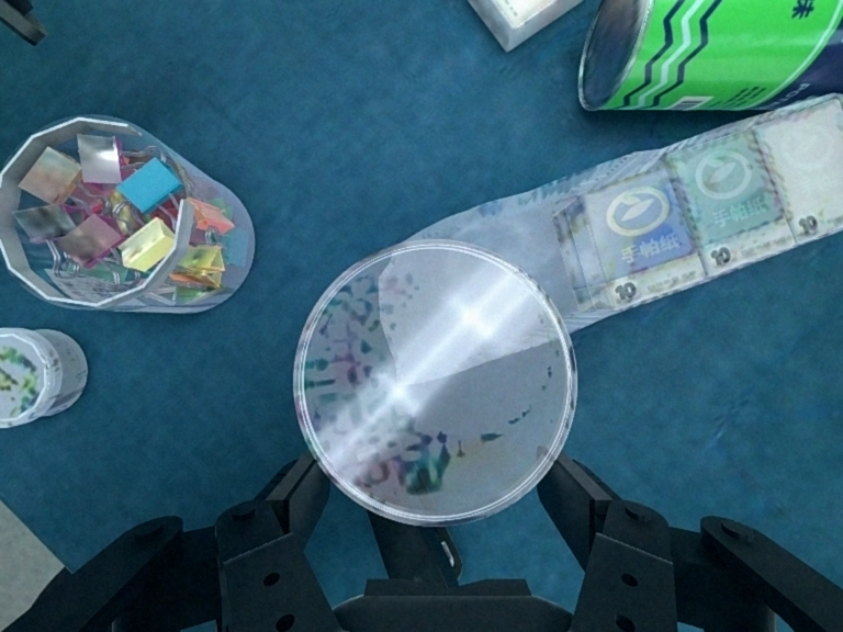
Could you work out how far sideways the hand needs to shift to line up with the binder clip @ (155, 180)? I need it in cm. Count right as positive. -14.2
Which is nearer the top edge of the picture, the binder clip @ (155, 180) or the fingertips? the binder clip @ (155, 180)
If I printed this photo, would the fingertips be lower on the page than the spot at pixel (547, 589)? no
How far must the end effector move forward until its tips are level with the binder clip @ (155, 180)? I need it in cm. 2.8
